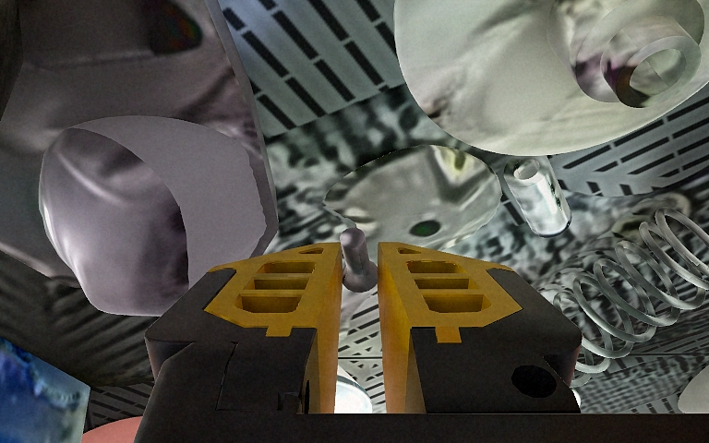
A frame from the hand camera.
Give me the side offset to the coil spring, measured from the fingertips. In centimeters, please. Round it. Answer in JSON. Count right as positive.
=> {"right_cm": 16}
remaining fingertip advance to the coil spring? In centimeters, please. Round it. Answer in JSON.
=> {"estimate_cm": 16}
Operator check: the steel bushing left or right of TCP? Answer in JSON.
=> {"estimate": "right"}
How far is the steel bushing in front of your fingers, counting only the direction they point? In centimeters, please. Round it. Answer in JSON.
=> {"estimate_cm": 15}
